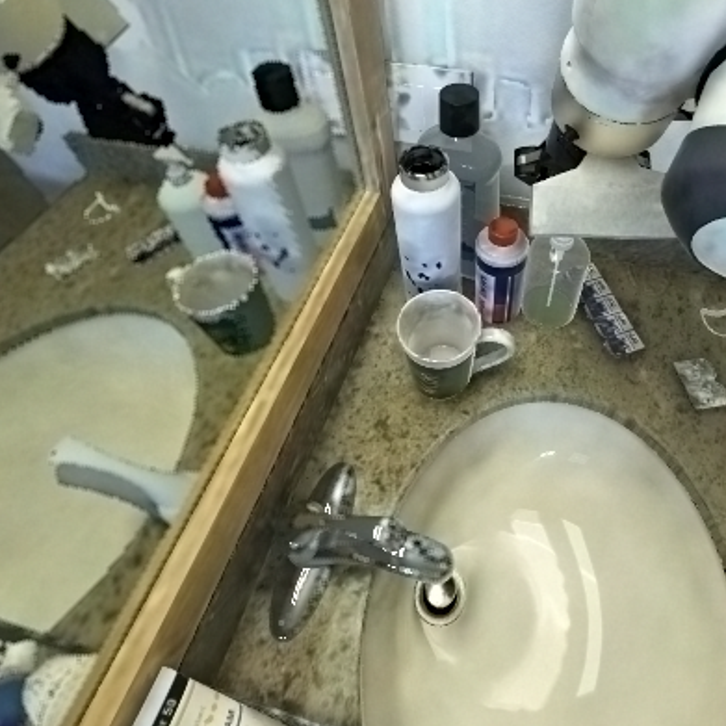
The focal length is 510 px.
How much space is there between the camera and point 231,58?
0.334 meters

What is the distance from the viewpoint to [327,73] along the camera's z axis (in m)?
0.450

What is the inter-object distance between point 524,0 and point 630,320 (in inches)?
16.16

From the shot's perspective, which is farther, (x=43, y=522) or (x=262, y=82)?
(x=262, y=82)

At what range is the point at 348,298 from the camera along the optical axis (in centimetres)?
59.8

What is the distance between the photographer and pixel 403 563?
0.471 metres

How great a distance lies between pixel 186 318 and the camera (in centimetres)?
37.8

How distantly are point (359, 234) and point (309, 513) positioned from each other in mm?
292

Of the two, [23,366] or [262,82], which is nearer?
[23,366]

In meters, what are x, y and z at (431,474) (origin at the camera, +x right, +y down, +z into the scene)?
(0.091, 0.116, 0.617)

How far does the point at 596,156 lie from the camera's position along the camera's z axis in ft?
1.025

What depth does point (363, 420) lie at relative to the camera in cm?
62.2

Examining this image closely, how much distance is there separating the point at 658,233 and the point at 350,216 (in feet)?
1.188

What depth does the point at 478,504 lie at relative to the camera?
0.692 meters

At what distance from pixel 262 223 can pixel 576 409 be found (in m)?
0.423

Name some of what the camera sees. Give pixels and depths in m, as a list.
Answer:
- white tall bottle (437, 188): 0.466 m
- faucet (285, 611): 0.533 m

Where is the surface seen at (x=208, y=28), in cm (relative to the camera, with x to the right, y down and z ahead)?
(-9.3, -21.3, 30.9)
